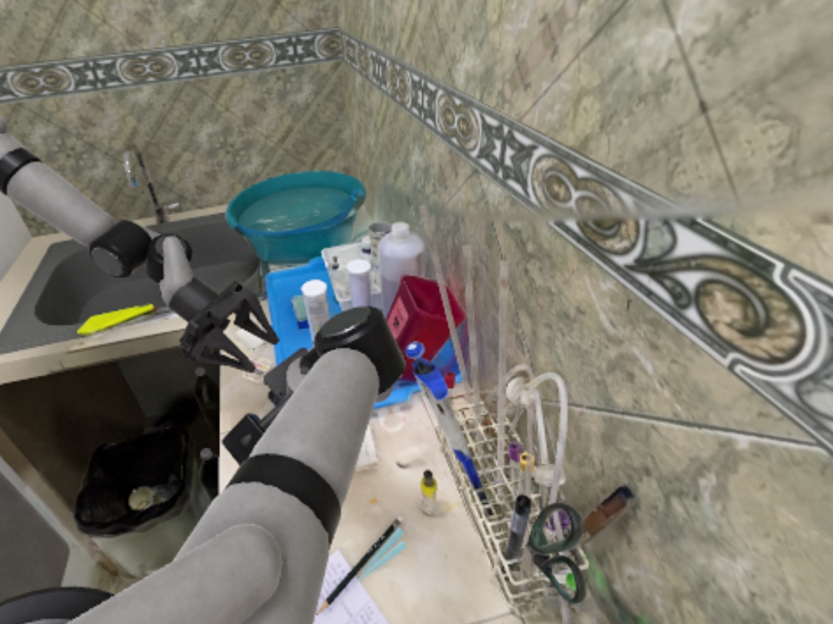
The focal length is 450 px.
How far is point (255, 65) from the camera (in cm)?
123.0
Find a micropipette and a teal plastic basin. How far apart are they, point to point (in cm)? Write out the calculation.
Micropipette: pixel (438, 406), depth ≈ 48.7 cm
Teal plastic basin: pixel (318, 218), depth ≈ 112.2 cm
Difference in the image plane ≈ 33.8 cm
Depth difference = 112.2 − 48.7 = 63.5 cm
Distance = √(difference in the image plane² + depth difference²) = √(33.8² + 63.5²) = 71.9 cm
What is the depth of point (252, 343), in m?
0.89
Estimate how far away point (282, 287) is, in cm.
103.7
